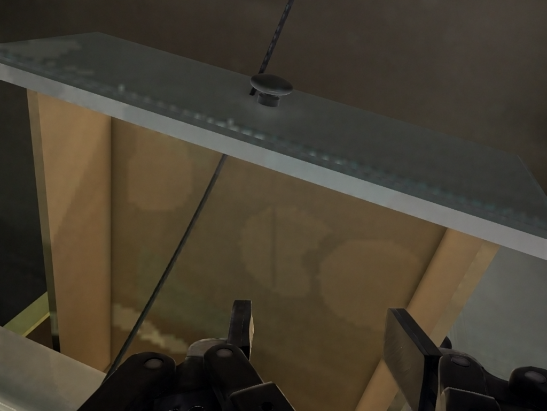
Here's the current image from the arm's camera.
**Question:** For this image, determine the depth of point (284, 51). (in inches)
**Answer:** 42.4 in.

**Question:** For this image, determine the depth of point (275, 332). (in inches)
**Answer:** 18.9 in.

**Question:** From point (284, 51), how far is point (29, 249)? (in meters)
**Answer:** 1.399 m.

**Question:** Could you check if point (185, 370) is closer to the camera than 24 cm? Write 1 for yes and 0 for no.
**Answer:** 1

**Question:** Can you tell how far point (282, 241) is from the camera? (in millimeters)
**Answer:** 420 mm.

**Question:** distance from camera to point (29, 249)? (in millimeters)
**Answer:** 1759 mm.

